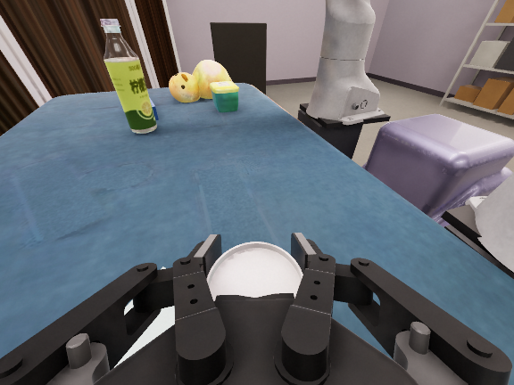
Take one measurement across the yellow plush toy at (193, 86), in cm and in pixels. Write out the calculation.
Physical size ≈ 19.4 cm
Edges: (173, 97), (225, 70)
Size in pixels = √((225 - 173)² + (97 - 70)²) = 59 px
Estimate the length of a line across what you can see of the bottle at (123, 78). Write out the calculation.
Physical size ≈ 6.2 cm
Edges: (113, 83), (142, 72)
Size in pixels = √((142 - 113)² + (83 - 72)²) = 31 px
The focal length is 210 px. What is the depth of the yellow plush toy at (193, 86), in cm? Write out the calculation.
Depth = focal length × physical size / size in pixels = 210 × 19.4 / 59 = 69.1 cm
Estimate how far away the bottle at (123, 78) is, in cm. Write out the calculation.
Depth = focal length × physical size / size in pixels = 210 × 6.2 / 31 = 42.0 cm
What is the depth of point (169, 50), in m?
1.506
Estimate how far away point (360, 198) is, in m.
0.328
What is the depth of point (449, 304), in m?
0.206
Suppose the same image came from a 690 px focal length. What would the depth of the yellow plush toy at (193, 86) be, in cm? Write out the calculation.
Depth = focal length × physical size / size in pixels = 690 × 19.4 / 59 = 226.9 cm
